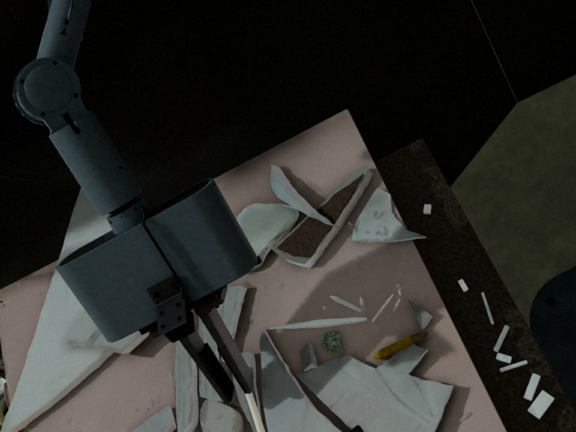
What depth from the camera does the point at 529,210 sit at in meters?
1.473

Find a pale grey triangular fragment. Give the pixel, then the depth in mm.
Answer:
(366, 230), 756 mm

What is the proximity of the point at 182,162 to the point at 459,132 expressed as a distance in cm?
62.5

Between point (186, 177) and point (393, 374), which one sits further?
point (186, 177)

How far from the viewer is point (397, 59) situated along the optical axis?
4.308 feet

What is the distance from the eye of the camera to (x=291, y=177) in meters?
0.818

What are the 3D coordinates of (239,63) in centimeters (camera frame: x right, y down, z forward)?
(-7.2, -22.5, 111.8)

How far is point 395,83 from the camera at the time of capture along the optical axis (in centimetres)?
133.4

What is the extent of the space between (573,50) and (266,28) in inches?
27.99

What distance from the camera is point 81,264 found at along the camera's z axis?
25.31 inches

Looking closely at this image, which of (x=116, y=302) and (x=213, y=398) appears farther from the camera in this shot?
(x=213, y=398)

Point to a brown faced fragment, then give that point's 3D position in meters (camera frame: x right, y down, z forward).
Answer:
(305, 250), at (0.018, 0.035, 0.761)

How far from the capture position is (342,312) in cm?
73.5

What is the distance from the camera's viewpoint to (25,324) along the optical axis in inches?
34.07

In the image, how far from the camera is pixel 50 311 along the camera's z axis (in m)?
0.847

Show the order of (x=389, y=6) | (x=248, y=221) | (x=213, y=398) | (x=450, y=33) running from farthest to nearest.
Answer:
(x=450, y=33), (x=389, y=6), (x=248, y=221), (x=213, y=398)

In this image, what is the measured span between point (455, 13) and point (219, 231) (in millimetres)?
887

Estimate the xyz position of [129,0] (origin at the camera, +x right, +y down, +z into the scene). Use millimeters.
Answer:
(-205, -279, 976)

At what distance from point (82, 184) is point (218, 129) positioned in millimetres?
525
